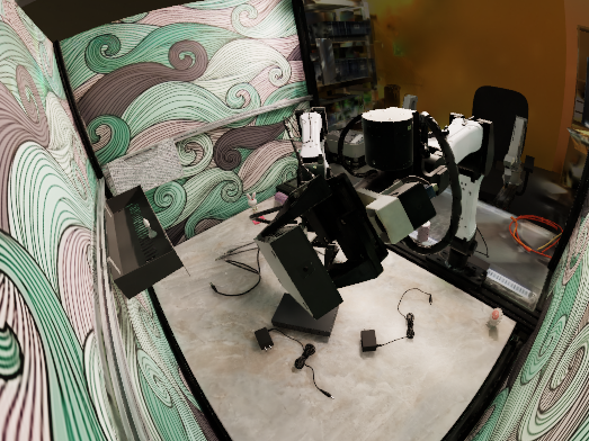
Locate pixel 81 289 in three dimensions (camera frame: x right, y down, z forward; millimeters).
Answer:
(-299, 97, 308)

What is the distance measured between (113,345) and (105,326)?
3.5 cm

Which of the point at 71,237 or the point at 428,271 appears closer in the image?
the point at 71,237

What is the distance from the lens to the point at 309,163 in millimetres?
705

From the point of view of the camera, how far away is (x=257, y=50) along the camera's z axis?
1.062m

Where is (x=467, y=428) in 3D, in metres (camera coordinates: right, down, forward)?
(0.392, 0.456, 0.420)

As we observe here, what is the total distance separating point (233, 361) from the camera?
63.3 centimetres

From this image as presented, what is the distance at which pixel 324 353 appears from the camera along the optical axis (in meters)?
0.624

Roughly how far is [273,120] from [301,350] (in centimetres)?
100.1

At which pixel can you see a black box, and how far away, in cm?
(310, 271), 19.9 cm

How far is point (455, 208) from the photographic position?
0.746 feet

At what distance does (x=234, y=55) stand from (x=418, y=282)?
109.1 centimetres

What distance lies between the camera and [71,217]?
0.398 metres

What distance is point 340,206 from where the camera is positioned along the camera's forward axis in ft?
0.986

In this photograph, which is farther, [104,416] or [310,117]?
[310,117]

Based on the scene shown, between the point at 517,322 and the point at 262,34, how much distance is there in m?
1.404

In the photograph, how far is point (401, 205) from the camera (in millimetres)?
200

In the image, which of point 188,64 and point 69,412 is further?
point 188,64
